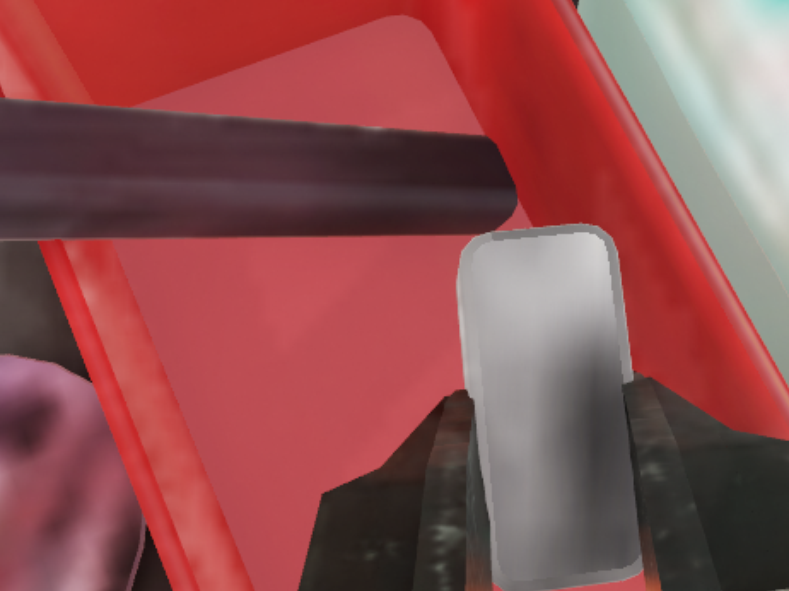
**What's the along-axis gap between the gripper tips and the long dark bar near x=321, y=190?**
1.7 inches.

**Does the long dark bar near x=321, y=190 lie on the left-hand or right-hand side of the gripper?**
Left.

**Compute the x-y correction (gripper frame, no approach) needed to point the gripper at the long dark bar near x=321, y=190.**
Left 1.3 inches, up 0.7 inches.

